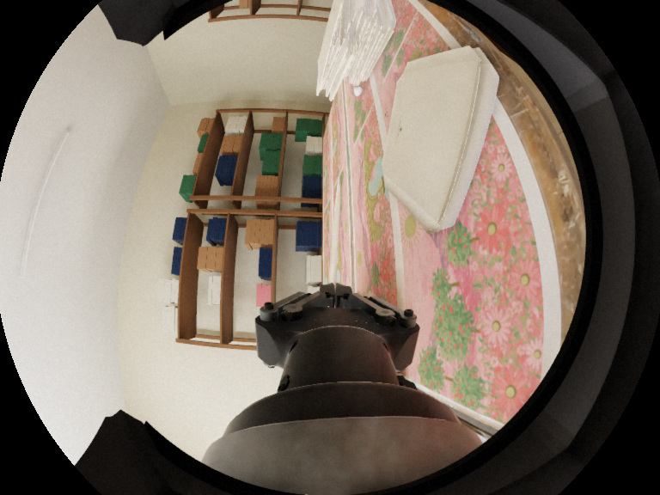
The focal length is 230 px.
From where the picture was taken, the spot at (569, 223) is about 9 cm away.
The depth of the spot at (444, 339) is 21 cm.
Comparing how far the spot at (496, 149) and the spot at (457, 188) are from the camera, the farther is the spot at (457, 188).
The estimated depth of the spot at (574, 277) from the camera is 8 cm.
